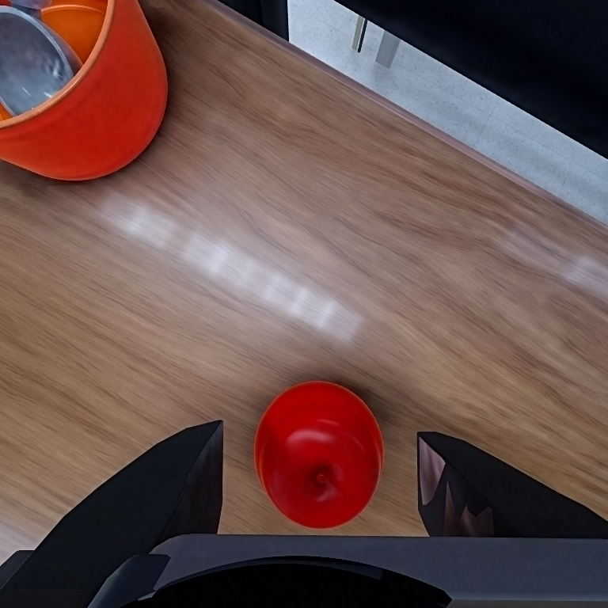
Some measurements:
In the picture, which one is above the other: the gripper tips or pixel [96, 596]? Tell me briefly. In the picture, the gripper tips are above pixel [96, 596].
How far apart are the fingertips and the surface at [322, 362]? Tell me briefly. Around 47mm, I'd say.
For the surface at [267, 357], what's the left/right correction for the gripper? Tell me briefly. It's 21mm left.
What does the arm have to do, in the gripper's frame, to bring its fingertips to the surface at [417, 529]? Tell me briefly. 44mm right, 54mm down and 42mm forward in the hand's frame.
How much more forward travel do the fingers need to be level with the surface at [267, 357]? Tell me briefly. 43mm or so.
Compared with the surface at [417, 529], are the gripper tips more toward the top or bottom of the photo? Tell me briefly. The gripper tips are nearer the top of the photo than the surface at [417, 529].
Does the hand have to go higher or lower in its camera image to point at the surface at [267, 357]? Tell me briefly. Up from the camera's view.
